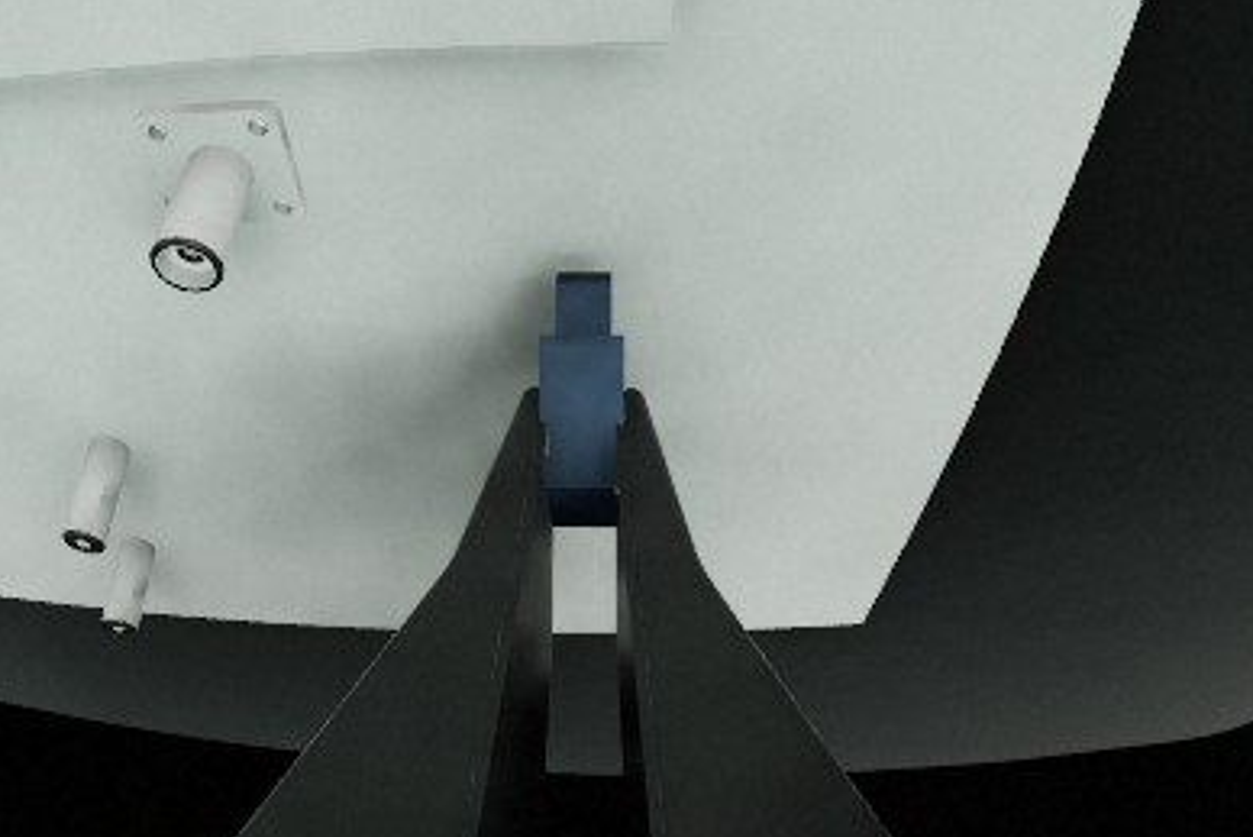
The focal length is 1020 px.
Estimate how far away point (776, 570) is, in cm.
19.4
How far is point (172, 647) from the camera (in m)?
0.254
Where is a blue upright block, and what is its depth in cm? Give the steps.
Location: (592, 476)
Edges: (581, 271), (581, 526)
Size in the image = 526 - 271 = 255 px
Actual size: about 2.9 cm
Distance = focal length * actual size / size in the image = 1020 * 2.9 / 255 = 11.6 cm
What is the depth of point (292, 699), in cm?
28.5
